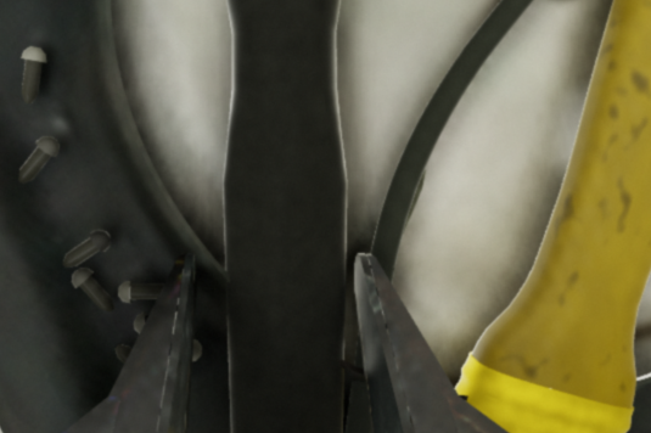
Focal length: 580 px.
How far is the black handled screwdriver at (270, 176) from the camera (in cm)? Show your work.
Real size ≈ 1.8 cm
Endpoints: (222, 176), (346, 176)
Size in the image = 346 - 222 = 124 px
Distance from the camera = focal length × real size / size in the image = 580 × 1.8 / 124 = 8.4 cm
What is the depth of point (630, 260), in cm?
8.7
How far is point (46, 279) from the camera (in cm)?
10.0
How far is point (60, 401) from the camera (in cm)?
9.9
